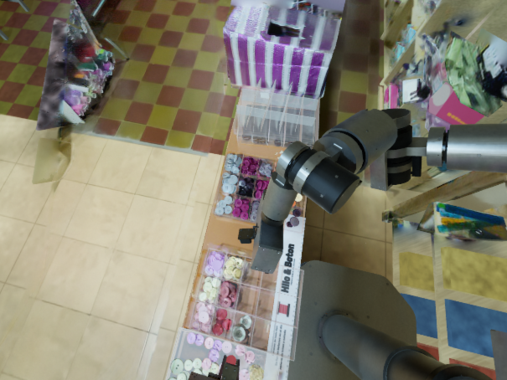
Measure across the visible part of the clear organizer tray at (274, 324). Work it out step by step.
True size ≈ 24.9 cm
Edges: (197, 290), (299, 315)
Size in the image = sqrt((299 - 197)^2 + (315 - 290)^2) = 105 px
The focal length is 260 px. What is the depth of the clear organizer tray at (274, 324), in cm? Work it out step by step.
Depth = focal length * true size / size in the image = 260 * 24.9 / 105 = 61.7 cm
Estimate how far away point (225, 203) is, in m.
0.724
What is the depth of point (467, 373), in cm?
50.4
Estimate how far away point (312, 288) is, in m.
1.217
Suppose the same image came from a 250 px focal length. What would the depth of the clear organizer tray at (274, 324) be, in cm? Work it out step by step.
Depth = focal length * true size / size in the image = 250 * 24.9 / 105 = 59.3 cm
